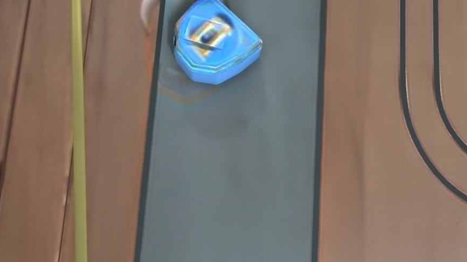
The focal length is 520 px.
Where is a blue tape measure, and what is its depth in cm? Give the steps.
Position in the image: (204, 59)
Endpoints: (182, 15), (239, 72)
Span in the image = sqrt((239 - 182)^2 + (72 - 15)^2) = 81 px
Physical span ≈ 6.3 cm
Distance from the camera = focal length * physical span / span in the image = 520 * 6.3 / 81 = 40.4 cm
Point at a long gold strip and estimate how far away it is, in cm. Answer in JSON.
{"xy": [80, 134], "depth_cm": 41.2}
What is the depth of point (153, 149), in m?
0.411
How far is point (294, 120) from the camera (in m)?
0.413
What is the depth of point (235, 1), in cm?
43.4
